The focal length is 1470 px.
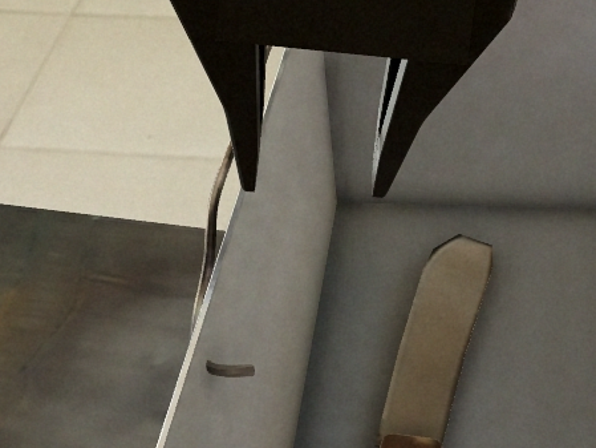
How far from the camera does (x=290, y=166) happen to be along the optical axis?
0.50 metres

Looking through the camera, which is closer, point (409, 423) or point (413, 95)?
point (413, 95)

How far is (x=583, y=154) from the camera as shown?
0.59 m

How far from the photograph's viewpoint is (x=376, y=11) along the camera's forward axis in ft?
0.79

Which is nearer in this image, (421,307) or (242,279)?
(242,279)

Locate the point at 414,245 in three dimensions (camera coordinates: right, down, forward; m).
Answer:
(0.047, 0.009, 0.595)

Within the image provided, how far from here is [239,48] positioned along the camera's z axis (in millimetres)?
329

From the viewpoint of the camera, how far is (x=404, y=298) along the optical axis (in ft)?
1.87

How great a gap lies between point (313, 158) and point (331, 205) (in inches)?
2.12

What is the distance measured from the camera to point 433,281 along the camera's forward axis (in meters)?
0.56

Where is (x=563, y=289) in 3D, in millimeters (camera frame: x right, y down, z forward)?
(102, 25, 568)

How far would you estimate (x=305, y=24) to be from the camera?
0.796 ft

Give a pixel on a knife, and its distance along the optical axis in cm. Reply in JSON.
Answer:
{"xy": [451, 319], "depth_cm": 54.9}

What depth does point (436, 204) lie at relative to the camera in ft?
2.02

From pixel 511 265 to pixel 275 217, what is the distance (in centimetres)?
14.0

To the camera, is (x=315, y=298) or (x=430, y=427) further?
(x=315, y=298)

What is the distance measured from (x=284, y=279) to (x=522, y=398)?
0.10 meters

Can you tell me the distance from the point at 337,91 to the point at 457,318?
10.4cm
